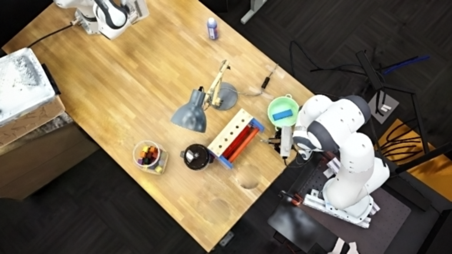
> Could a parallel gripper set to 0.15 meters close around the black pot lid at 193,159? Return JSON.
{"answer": true}
